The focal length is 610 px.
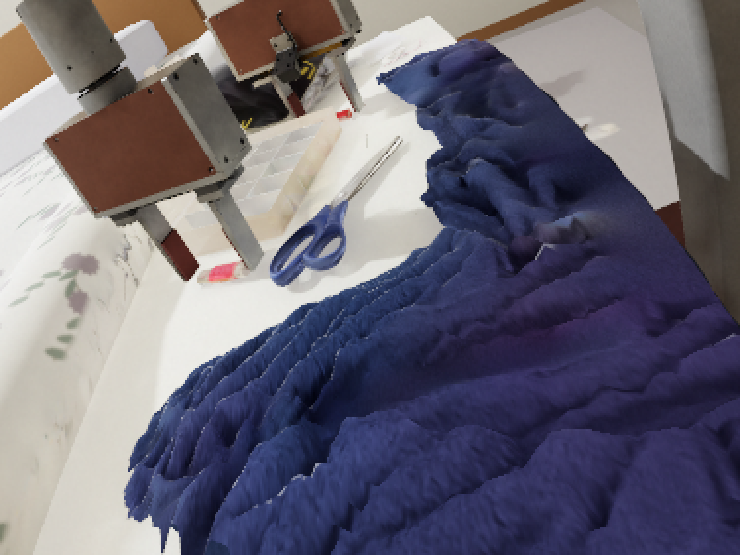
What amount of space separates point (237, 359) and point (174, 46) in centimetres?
135.3

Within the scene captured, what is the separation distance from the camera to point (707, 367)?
0.24 meters

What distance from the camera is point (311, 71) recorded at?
2.445 feet

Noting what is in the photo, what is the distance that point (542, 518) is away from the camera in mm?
208

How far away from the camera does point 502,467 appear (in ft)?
0.76

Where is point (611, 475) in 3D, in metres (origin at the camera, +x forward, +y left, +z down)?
(0.215, -0.094, 0.076)

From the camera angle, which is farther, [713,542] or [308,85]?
[308,85]

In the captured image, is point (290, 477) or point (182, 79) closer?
point (290, 477)

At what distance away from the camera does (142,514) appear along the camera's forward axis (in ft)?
0.92

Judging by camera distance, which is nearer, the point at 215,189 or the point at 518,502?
the point at 518,502

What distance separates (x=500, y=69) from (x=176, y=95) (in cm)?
34.9

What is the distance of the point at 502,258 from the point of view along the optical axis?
332mm

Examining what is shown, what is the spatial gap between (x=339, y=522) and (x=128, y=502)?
13.8cm

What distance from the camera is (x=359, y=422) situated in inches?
10.22

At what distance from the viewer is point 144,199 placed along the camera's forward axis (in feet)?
1.45

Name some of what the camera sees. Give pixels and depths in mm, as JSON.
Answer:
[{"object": "navy blue cloth", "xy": [308, 473], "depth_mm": 255}, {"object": "blue handled scissors", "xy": [331, 217], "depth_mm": 481}]

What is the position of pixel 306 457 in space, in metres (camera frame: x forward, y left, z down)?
(0.259, 0.027, 0.080)

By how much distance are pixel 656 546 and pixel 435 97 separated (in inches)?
19.84
